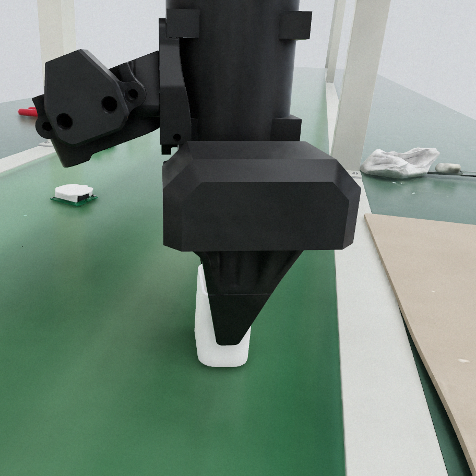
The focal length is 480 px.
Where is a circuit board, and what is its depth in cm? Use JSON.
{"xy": [76, 194], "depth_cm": 48.4}
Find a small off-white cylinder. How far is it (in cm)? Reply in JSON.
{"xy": [453, 167], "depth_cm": 65.1}
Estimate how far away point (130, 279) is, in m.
0.344
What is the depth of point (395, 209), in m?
0.521
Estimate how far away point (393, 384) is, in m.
0.245
